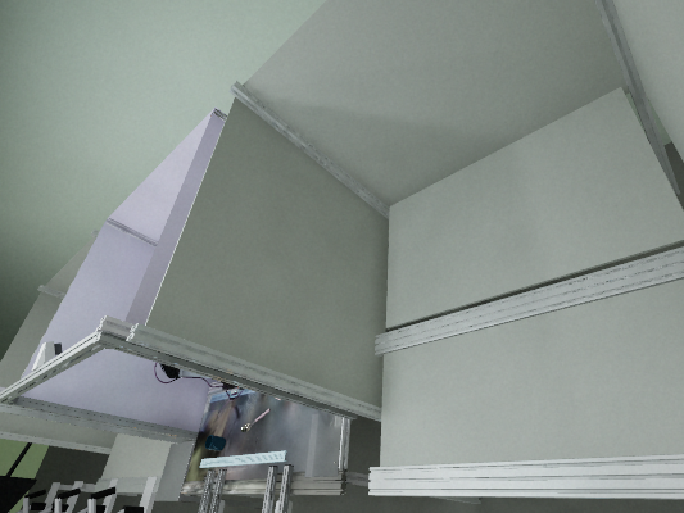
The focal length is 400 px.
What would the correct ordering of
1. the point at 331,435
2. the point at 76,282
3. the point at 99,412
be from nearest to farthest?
the point at 331,435, the point at 99,412, the point at 76,282

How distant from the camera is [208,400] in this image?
2536 millimetres

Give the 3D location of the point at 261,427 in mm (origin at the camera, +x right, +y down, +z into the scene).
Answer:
(-399, 861, 2042)

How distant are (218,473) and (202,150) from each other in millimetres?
1582

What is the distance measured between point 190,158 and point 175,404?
1437 millimetres

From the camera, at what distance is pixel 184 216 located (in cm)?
145.8

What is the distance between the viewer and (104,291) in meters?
2.370

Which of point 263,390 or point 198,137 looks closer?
point 263,390

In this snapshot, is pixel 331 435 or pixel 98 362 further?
pixel 98 362

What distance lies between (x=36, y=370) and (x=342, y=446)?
117.0 centimetres

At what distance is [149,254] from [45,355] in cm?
116.3

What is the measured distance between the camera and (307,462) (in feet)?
5.612

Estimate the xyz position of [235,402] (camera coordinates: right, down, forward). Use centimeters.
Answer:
(-59.6, 82.7, 231.5)

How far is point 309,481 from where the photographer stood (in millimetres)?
1669

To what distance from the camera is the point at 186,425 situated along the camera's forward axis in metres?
2.433

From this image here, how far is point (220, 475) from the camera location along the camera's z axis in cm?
205.2

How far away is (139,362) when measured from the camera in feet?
7.774

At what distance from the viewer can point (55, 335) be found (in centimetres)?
213.6

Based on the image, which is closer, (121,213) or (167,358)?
(167,358)

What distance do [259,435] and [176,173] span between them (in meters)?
1.393

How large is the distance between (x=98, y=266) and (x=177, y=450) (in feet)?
3.977

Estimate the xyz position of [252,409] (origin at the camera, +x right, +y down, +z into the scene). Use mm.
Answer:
(-470, 816, 2166)

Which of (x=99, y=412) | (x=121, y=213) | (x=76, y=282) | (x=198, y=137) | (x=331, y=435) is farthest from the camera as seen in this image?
(x=121, y=213)
